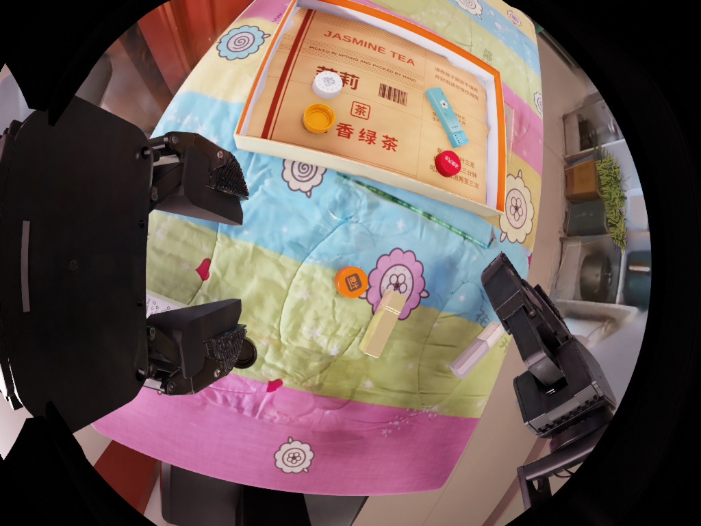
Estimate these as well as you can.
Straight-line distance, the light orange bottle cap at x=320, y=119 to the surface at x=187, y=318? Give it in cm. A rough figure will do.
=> 23 cm
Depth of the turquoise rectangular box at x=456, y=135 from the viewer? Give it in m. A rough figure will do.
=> 0.29 m
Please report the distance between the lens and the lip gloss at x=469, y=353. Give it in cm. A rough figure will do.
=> 30 cm
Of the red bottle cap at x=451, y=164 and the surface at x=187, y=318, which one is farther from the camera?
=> The red bottle cap at x=451, y=164
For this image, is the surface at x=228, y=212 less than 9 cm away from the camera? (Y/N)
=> N
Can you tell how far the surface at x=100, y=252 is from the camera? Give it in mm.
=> 49 mm
